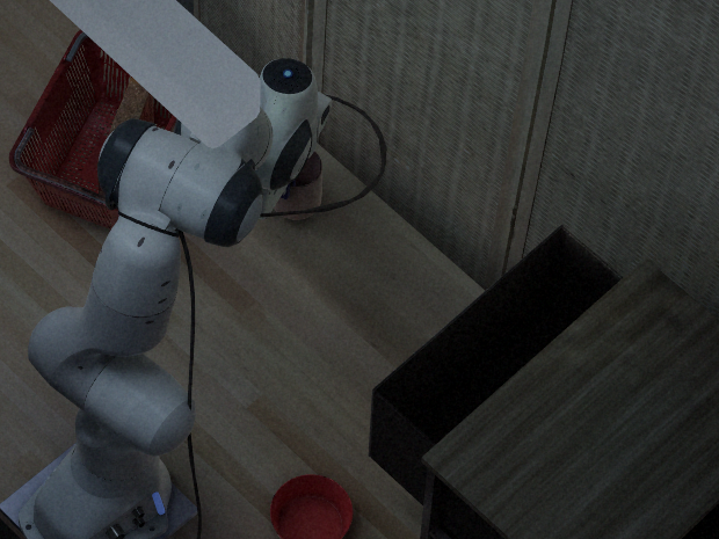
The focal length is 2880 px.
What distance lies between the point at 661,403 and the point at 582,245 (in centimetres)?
26.7

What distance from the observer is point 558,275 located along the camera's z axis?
3.98 m

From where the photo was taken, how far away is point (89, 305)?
3.71 metres

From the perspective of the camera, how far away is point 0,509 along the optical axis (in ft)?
13.51

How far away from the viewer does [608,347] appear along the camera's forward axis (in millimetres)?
3756

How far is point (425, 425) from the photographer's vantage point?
155.15 inches

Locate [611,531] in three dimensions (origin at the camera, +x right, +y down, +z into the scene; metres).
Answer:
(0.317, 0.330, 3.628)

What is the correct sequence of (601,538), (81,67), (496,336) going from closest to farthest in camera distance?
(601,538) → (496,336) → (81,67)

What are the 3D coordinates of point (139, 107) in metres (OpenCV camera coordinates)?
(-0.330, -0.244, 4.328)

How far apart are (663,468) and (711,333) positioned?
21.0cm

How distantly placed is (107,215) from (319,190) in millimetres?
319

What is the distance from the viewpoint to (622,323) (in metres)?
3.77

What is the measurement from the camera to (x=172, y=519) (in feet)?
13.51

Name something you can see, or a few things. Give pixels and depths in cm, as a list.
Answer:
- red basket (48, 104): 432.6 cm
- red bowl (322, 499): 415.2 cm

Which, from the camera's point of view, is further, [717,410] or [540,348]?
[540,348]

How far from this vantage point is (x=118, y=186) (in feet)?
11.95

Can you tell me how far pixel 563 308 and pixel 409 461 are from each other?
0.37m

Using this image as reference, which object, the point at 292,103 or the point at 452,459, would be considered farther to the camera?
the point at 292,103
